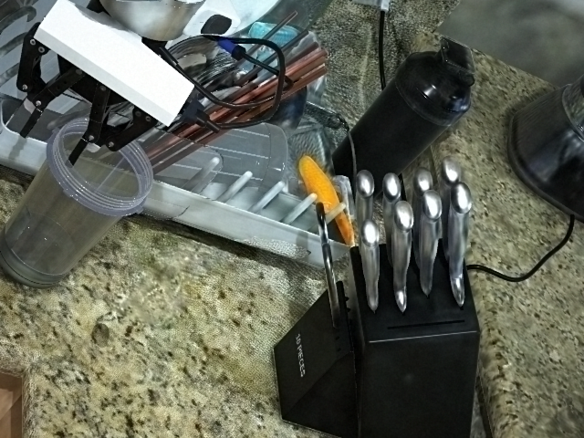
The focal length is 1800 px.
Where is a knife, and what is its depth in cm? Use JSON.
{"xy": [455, 210], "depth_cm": 164.2}
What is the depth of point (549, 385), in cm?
189.5
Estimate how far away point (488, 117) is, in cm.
218.1
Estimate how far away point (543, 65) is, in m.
2.32
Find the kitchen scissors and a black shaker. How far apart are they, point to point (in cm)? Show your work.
Kitchen scissors: at (331, 281), depth ~ 165.8 cm
Black shaker: at (387, 145), depth ~ 202.5 cm
Gap across the image ~ 15.7 cm
Depth gap = 202.5 - 165.8 = 36.7 cm
Total distance = sqrt(gap across the image**2 + depth gap**2) = sqrt(15.7**2 + 36.7**2) = 39.9 cm
